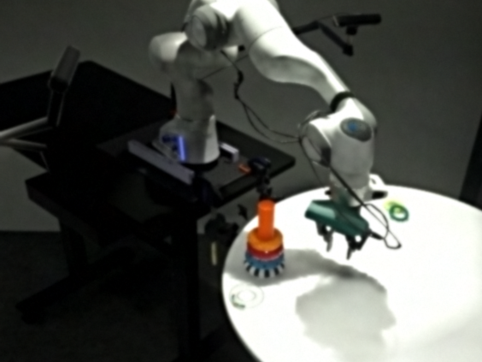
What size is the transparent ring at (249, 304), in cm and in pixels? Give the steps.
Physical size ≈ 8.4 cm
Edges: (228, 296), (264, 296)
Size in the image = 264 − 228 = 36 px
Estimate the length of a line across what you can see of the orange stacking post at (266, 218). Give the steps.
Physical size ≈ 10.3 cm
Edges: (266, 200), (266, 241)
Size in the image = 241 − 200 = 41 px
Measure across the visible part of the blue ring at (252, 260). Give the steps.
Physical size ≈ 9.1 cm
Edges: (246, 259), (282, 261)
Size in the image = √((282 − 246)² + (261 − 259)²) = 36 px
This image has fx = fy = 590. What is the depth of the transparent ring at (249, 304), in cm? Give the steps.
Depth = focal length × physical size ÷ size in the image = 590 × 8.4 ÷ 36 = 137.7 cm
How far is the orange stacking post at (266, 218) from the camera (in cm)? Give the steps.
Depth = focal length × physical size ÷ size in the image = 590 × 10.3 ÷ 41 = 148.2 cm
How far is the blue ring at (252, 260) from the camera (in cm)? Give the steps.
Depth = focal length × physical size ÷ size in the image = 590 × 9.1 ÷ 36 = 149.1 cm
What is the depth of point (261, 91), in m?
2.899
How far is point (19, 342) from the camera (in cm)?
261.3
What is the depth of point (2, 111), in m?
2.093
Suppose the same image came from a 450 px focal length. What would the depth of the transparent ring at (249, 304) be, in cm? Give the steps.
Depth = focal length × physical size ÷ size in the image = 450 × 8.4 ÷ 36 = 105.0 cm
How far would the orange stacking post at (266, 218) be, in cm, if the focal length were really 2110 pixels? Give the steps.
Depth = focal length × physical size ÷ size in the image = 2110 × 10.3 ÷ 41 = 530.1 cm
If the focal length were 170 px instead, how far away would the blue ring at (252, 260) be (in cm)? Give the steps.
Depth = focal length × physical size ÷ size in the image = 170 × 9.1 ÷ 36 = 43.0 cm
